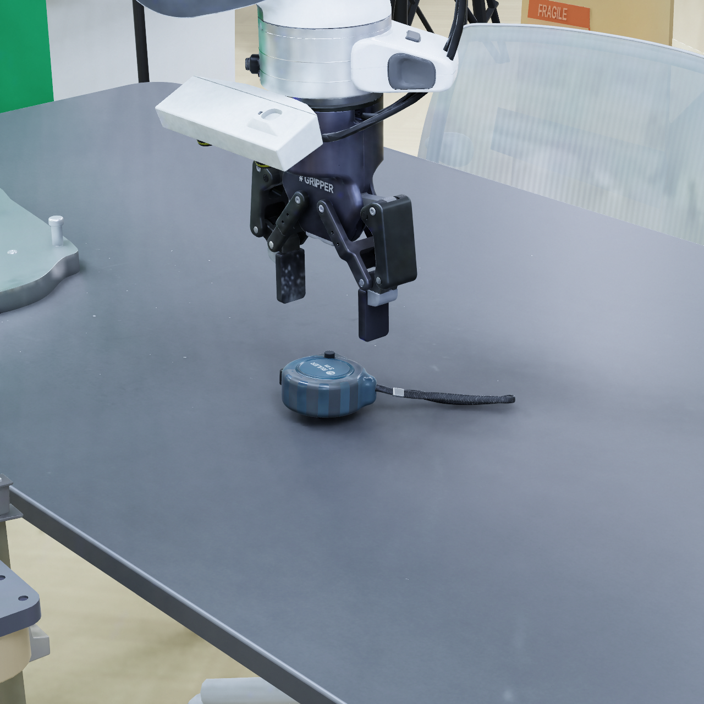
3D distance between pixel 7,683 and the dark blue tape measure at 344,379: 1 foot
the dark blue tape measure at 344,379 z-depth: 4 feet
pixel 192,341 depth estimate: 5 feet
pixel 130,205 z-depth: 6 feet
